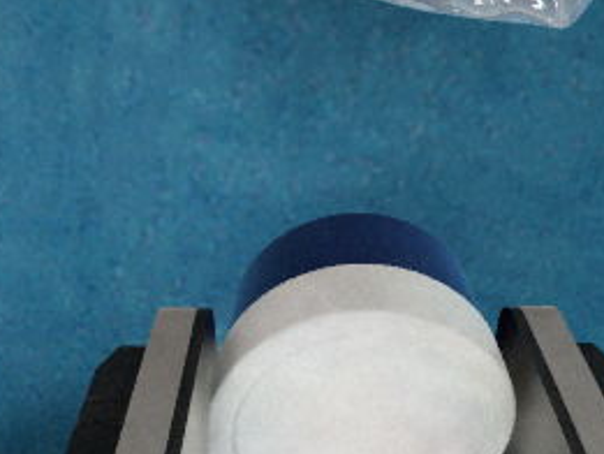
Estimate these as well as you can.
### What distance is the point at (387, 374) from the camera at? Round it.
Roughly 9 cm.

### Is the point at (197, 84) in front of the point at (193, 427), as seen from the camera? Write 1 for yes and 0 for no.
0

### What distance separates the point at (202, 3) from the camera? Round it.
Roughly 15 cm.

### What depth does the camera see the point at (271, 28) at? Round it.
Roughly 15 cm.

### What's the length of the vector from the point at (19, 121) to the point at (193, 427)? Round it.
Roughly 10 cm.

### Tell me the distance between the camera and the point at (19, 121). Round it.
Roughly 16 cm.

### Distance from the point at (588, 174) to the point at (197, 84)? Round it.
Roughly 9 cm.

